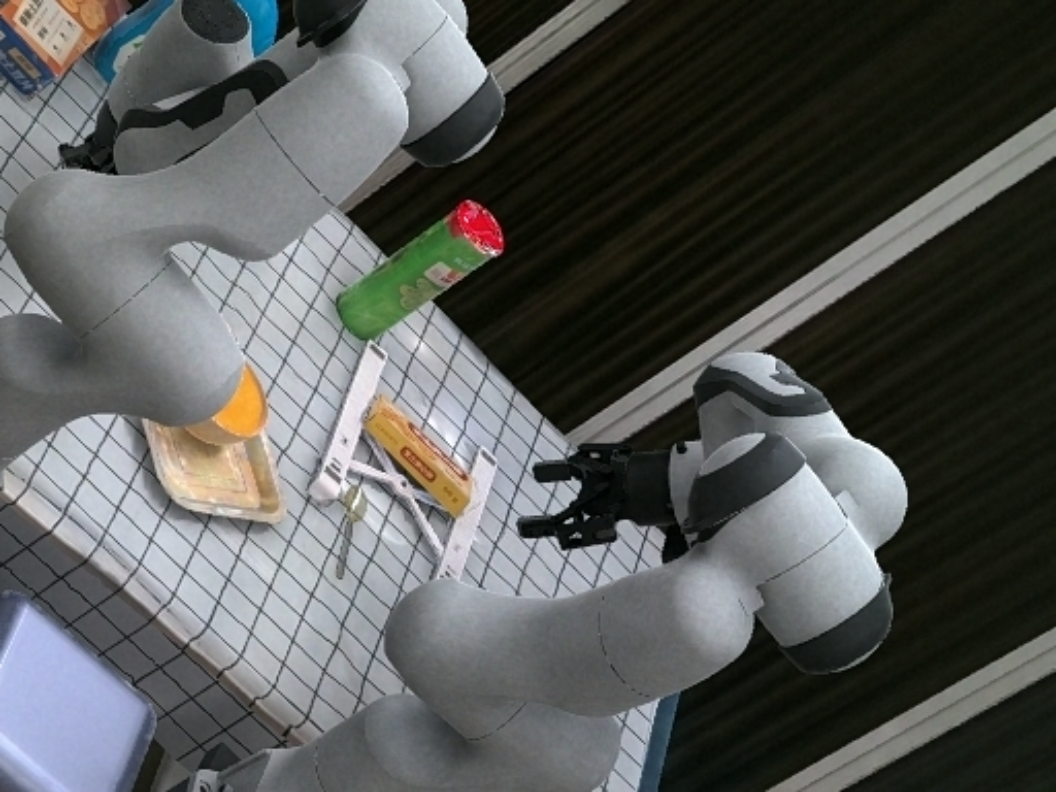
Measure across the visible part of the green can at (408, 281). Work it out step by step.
Physical size: about 6.6 cm
Edges: (390, 255), (424, 303)
Size in pixels = sqrt((424 - 390)^2 + (303 - 255)^2) = 59 px
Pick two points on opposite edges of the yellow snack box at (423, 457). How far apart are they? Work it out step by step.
Physical size: about 15.2 cm
Edges: (372, 406), (469, 503)
Size in pixels = sqrt((469 - 372)^2 + (503 - 406)^2) = 137 px
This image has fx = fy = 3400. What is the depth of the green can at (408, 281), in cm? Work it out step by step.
Distance = focal length * physical size / size in pixels = 3400 * 6.6 / 59 = 380.3 cm
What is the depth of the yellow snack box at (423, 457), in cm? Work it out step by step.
Distance = focal length * physical size / size in pixels = 3400 * 15.2 / 137 = 377.2 cm
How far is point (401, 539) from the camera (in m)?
3.715
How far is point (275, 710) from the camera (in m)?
3.419
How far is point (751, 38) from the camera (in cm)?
422.3
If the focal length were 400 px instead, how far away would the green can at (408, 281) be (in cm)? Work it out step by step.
Distance = focal length * physical size / size in pixels = 400 * 6.6 / 59 = 44.7 cm
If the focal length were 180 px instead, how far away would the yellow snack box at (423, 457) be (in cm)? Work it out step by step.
Distance = focal length * physical size / size in pixels = 180 * 15.2 / 137 = 20.0 cm
